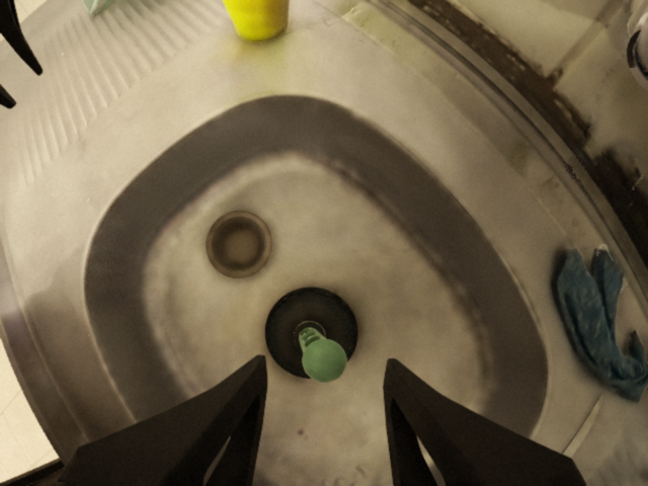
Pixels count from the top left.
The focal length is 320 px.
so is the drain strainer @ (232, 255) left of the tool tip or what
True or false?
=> True
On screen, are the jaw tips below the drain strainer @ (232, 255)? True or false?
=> True
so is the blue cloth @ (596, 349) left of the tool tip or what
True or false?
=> False
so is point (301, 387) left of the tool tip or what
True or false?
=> True
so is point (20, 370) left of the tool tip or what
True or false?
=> True
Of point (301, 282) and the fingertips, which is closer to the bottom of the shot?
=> The fingertips
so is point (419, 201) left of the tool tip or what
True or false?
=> False
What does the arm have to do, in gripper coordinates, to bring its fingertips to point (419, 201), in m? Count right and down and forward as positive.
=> (0.084, -0.023, 0.194)
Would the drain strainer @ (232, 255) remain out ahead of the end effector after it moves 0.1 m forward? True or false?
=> True
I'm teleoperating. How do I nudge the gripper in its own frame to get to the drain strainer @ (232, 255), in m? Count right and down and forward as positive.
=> (-0.101, 0.039, 0.217)
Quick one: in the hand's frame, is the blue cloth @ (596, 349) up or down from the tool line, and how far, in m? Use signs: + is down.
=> 0.070
